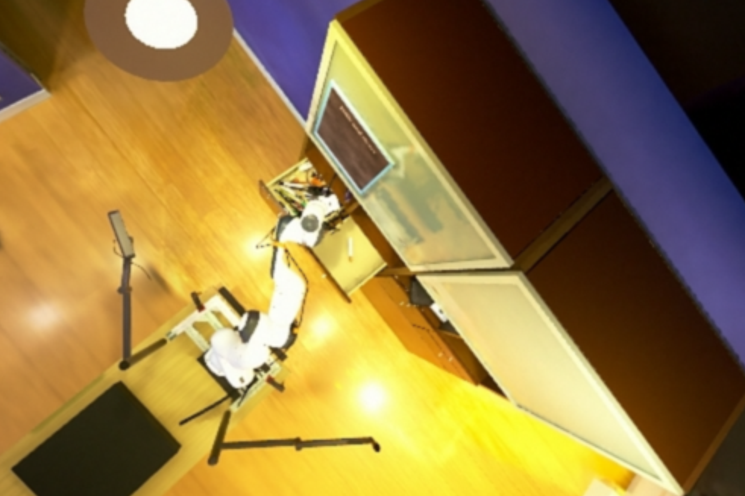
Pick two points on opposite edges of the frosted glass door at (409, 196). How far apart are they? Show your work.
Real size ≈ 69.6 cm
Edge pixels: (318, 72), (462, 268)
Size in the image = √((462 − 318)² + (268 − 72)²) = 243 px
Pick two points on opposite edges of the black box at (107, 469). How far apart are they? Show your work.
Real size ≈ 42.3 cm
Edge pixels: (65, 423), (131, 495)
Size in the image = √((131 − 65)² + (495 − 423)²) = 98 px
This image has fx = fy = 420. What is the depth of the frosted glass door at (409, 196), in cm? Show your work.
Distance = focal length × real size / size in the image = 420 × 69.6 / 243 = 120.3 cm
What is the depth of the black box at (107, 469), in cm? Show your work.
Distance = focal length × real size / size in the image = 420 × 42.3 / 98 = 181.3 cm
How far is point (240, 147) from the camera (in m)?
2.959
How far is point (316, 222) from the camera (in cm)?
159.5
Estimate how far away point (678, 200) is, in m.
1.022
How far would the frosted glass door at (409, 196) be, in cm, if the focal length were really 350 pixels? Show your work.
Distance = focal length × real size / size in the image = 350 × 69.6 / 243 = 100.2 cm
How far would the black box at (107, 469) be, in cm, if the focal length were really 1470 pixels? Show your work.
Distance = focal length × real size / size in the image = 1470 × 42.3 / 98 = 634.5 cm
